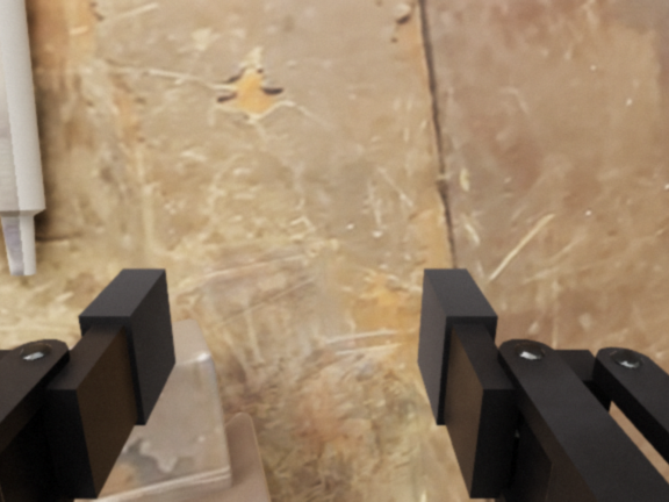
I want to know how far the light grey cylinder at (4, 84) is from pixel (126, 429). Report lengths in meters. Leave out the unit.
0.148
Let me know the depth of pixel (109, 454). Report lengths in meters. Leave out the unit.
0.065
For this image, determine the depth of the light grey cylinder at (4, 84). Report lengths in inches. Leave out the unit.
6.7
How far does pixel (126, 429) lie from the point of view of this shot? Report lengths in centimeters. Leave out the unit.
7.1
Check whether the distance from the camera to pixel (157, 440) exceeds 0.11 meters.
yes
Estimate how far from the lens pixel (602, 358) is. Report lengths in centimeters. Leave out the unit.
6.1
